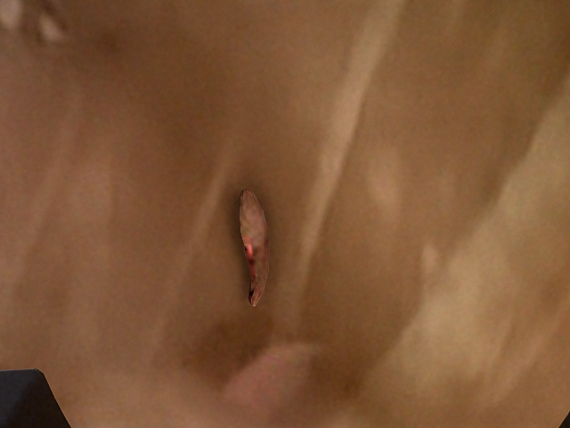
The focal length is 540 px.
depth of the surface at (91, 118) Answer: The surface at (91, 118) sits about 176 mm away.
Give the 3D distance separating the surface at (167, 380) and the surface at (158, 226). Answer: About 57 mm.
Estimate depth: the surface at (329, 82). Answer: About 180 mm from the camera.
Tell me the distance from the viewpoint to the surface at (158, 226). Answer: Approximately 185 mm.
